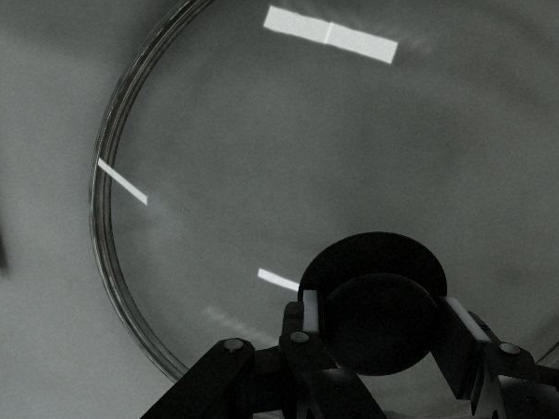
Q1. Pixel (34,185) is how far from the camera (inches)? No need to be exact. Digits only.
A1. 8

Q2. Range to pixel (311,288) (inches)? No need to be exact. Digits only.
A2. 6

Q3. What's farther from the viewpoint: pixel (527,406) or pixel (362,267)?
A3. pixel (362,267)

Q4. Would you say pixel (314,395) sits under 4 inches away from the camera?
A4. yes

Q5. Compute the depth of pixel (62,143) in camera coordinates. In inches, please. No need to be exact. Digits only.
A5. 8

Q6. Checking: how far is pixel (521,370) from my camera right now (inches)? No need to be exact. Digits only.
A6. 4

